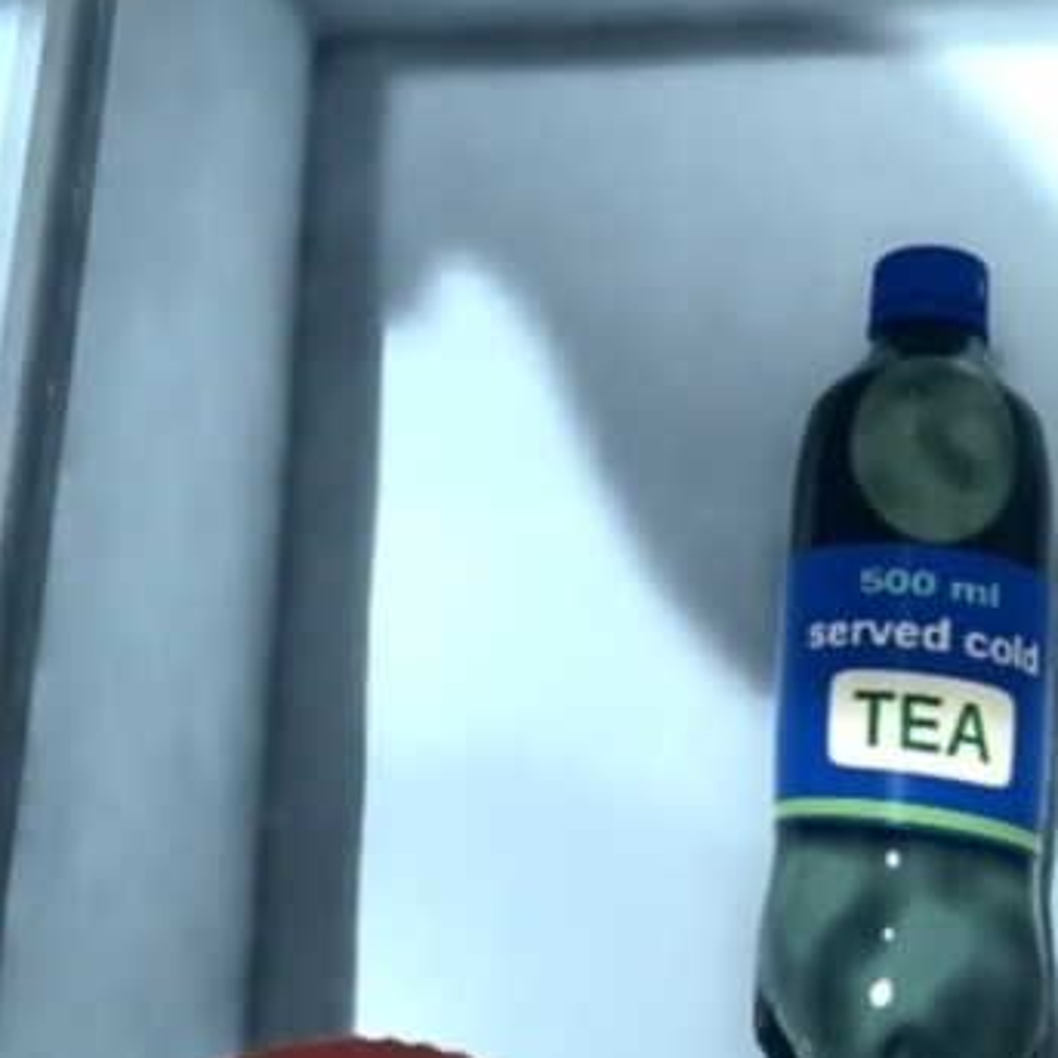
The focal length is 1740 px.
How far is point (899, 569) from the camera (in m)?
0.403
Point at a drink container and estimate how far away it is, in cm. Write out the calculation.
Location: (948, 751)
Endpoints: (774, 716), (1048, 722)
Apparent span = √((1048 − 774)² + (722 − 716)²) = 274 px
Physical span ≈ 6.1 cm
Distance = focal length × physical span / apparent span = 1740 × 6.1 / 274 = 38.7 cm
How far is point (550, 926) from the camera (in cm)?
44.4
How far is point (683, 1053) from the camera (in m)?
0.427
